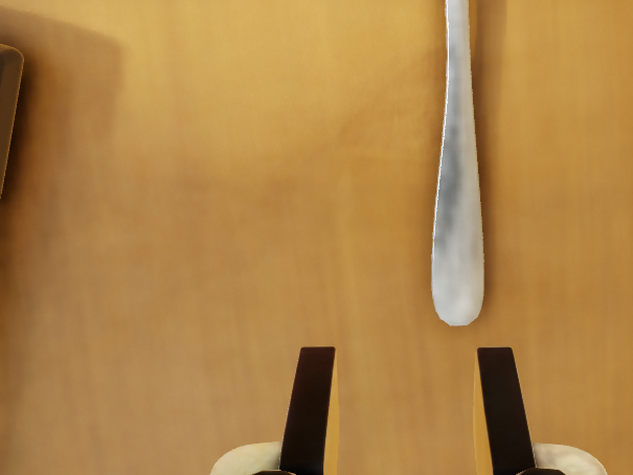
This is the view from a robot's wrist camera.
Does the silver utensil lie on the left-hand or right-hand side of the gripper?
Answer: Right.
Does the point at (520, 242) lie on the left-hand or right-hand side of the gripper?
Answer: Right.
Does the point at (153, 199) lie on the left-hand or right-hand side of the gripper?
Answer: Left.
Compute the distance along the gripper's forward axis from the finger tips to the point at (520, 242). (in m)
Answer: 0.083 metres.
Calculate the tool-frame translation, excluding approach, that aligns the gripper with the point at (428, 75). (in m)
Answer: Right by 0.007 metres, up by 0.036 metres.
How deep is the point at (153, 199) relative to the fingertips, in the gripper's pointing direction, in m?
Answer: 0.087 metres.
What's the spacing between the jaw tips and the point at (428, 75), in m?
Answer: 0.103 metres.
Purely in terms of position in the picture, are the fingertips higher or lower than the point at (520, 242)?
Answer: Lower.
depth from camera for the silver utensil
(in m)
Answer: 0.253 metres.
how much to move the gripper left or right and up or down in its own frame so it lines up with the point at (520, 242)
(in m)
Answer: Right by 0.034 metres, down by 0.010 metres.
